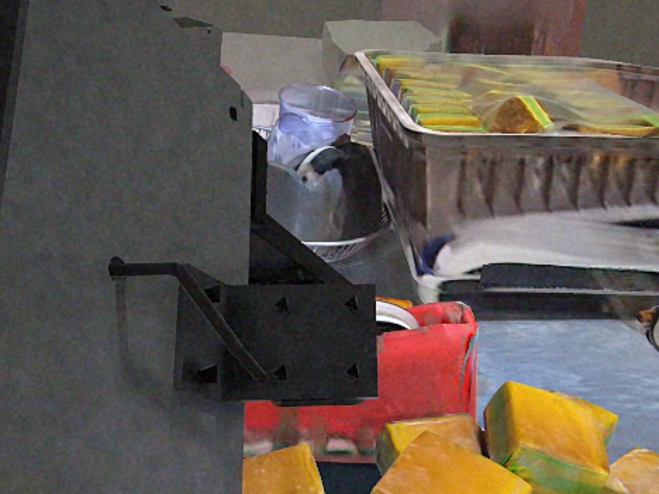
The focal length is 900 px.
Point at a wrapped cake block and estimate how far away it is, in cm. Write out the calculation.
Location: (530, 421)
Endpoints: (483, 423), (609, 465)
Size in the image = √((609 - 483)² + (465 - 423)²) = 133 px
True size ≈ 9.3 cm
Distance = focal length × true size / size in the image = 900 × 9.3 / 133 = 62.9 cm
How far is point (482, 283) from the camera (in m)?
0.979
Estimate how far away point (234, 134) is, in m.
0.228
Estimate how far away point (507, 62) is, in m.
1.285
